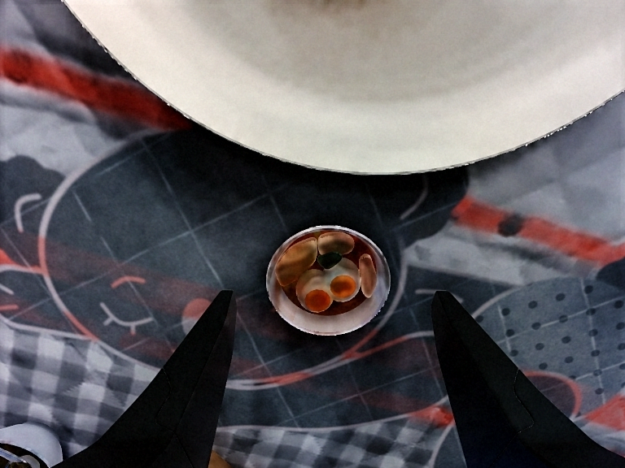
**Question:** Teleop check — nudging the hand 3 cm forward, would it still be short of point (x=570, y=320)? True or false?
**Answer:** False.

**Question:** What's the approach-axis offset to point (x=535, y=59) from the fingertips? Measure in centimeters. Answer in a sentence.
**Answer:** The remaining forward travel before the fingers are even with point (x=535, y=59) is 4.1 cm.

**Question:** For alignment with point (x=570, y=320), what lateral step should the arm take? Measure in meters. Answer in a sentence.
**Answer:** The arm's lateral step to align the jaws with point (x=570, y=320) is 0.100 m to the right.

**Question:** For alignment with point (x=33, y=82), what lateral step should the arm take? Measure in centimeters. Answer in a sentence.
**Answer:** The left/right displacement of point (x=33, y=82) relative to the tool tip is 10.0 cm to the left.

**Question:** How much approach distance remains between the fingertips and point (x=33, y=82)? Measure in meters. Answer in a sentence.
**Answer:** Measured along the approach axis, the fingertips are short of point (x=33, y=82) by 0.047 m.

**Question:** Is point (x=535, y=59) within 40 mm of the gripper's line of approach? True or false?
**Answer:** False.

